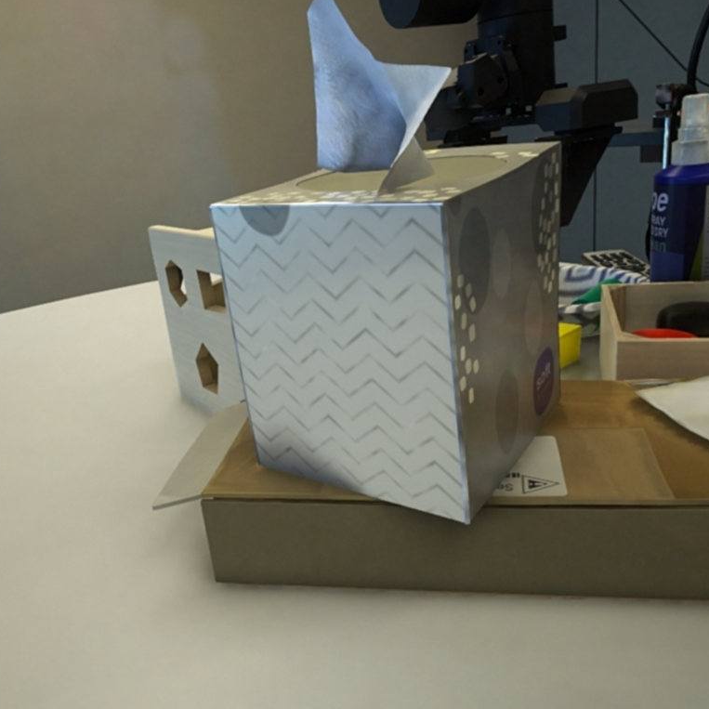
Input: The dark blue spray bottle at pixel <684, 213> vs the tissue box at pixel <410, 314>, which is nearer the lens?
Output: tissue box
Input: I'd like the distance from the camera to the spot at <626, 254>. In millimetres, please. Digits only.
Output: 784
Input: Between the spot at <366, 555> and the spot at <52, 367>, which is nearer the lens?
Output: spot at <366, 555>
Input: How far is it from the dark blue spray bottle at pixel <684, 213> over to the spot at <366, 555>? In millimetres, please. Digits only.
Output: 362
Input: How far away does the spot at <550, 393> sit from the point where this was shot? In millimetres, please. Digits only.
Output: 339
